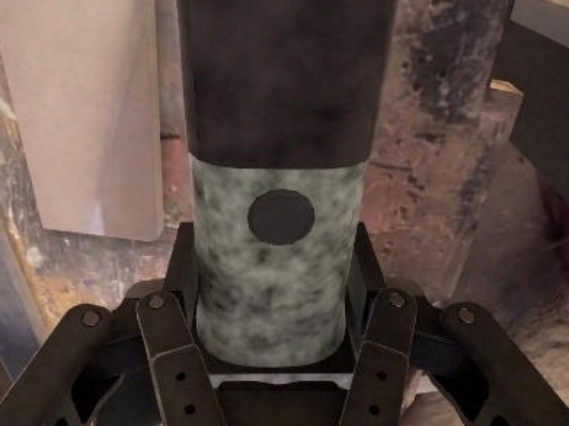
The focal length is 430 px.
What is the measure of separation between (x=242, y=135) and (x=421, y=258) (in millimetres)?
195

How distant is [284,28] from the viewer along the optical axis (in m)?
0.095

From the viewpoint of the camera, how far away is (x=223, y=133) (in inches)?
4.28

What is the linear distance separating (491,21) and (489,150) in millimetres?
66

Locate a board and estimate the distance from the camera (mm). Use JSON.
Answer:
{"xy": [89, 156], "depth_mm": 217}

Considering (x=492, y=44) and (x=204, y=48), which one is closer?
(x=204, y=48)

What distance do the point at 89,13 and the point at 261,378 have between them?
16.6 cm

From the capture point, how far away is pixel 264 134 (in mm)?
109

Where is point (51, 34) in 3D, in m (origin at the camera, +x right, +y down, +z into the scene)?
(-0.105, -0.080, 0.181)

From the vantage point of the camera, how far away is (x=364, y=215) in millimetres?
255

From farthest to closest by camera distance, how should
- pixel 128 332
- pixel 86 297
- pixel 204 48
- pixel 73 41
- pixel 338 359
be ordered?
pixel 86 297 > pixel 73 41 > pixel 338 359 > pixel 128 332 > pixel 204 48

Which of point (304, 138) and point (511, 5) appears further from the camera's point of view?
point (511, 5)

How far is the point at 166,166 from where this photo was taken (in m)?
0.239

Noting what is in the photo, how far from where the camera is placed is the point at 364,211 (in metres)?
0.253

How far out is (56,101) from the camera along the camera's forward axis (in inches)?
7.87

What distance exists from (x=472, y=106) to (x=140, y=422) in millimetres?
216

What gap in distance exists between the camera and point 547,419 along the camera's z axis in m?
0.102

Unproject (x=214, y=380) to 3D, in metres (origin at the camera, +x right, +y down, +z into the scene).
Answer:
(-0.026, 0.061, 0.156)
